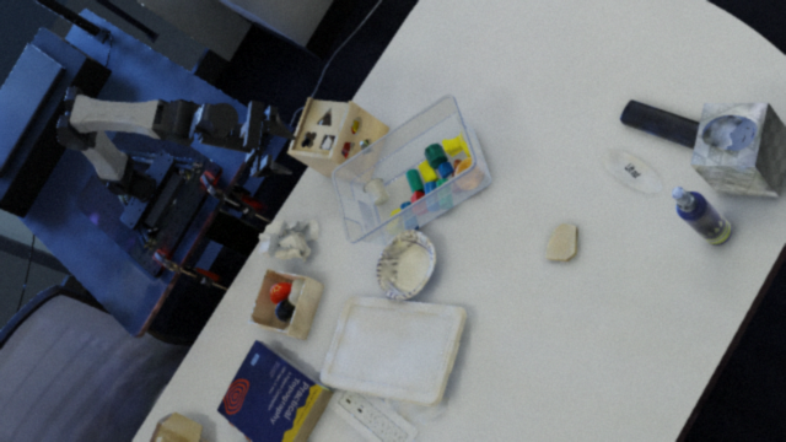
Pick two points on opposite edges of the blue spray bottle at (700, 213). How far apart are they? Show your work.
Real size ≈ 4.9 cm
Edges: (689, 225), (710, 204)
Size in pixels = sqrt((710 - 689)^2 + (225 - 204)^2) = 30 px
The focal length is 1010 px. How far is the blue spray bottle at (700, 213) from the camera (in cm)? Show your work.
Distance = focal length * real size / size in pixels = 1010 * 4.9 / 30 = 165.0 cm
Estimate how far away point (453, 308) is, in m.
1.988
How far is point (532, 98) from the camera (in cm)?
210.1
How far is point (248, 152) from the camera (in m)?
2.047
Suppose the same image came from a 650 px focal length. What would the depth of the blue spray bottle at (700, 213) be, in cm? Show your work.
Distance = focal length * real size / size in pixels = 650 * 4.9 / 30 = 106.2 cm
